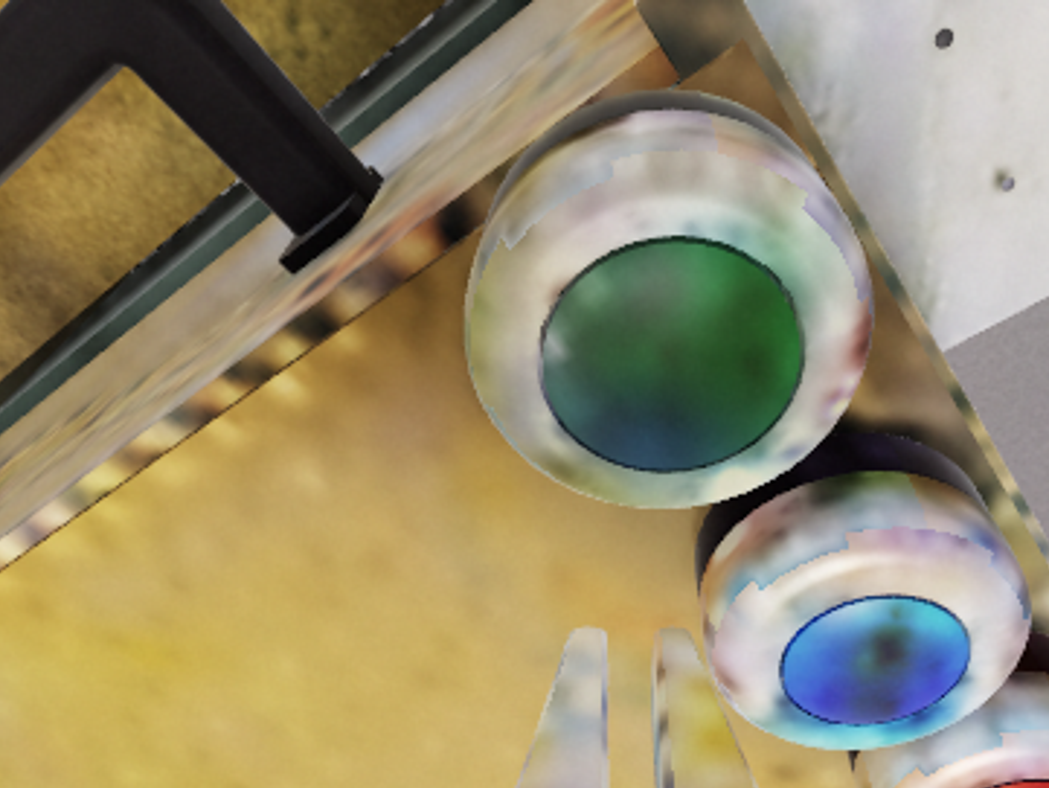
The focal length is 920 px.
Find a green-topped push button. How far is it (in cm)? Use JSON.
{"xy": [605, 196], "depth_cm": 13.8}
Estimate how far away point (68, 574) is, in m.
0.231
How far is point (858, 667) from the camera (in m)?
0.193
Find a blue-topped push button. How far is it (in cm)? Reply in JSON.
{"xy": [841, 504], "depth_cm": 18.6}
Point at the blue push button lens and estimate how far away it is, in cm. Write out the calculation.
Location: (855, 646)
Edges: (788, 688), (961, 630)
Span in the image = √((961 − 788)² + (688 − 630)²) = 182 px
Physical span ≈ 3.8 cm
Distance = focal length × physical span ÷ span in the image = 920 × 3.8 ÷ 182 = 19.2 cm
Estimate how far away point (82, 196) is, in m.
0.389
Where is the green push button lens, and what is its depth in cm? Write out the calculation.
Location: (672, 391)
Edges: (543, 353), (798, 353)
Span in the image = 798 − 543 = 255 px
Physical span ≈ 4.2 cm
Distance = focal length × physical span ÷ span in the image = 920 × 4.2 ÷ 255 = 15.2 cm
